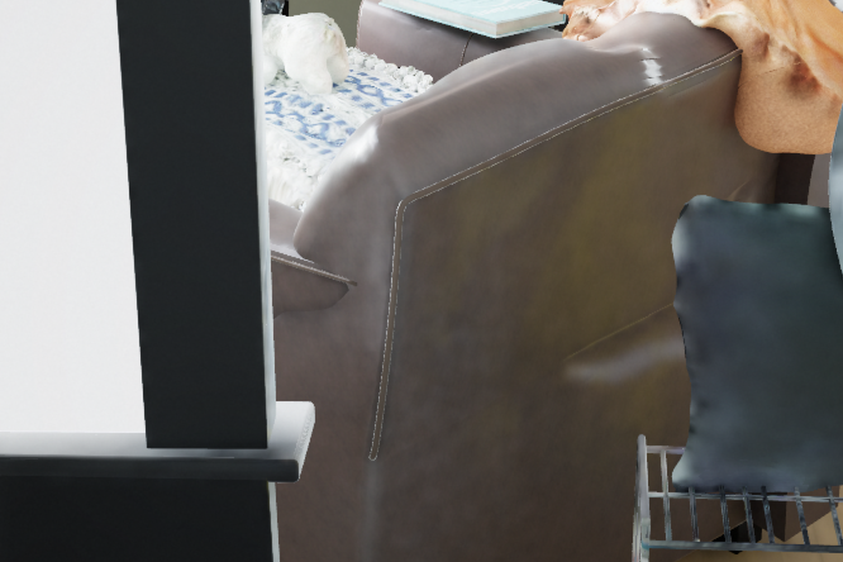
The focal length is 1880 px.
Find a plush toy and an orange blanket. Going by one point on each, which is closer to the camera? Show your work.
Plush toy: at (295, 41), depth ≈ 244.2 cm
Orange blanket: at (804, 31), depth ≈ 219.5 cm
Depths: 219.5 < 244.2
Closer: orange blanket
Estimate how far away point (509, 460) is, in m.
2.168
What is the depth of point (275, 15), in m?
2.498
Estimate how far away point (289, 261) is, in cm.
198.6
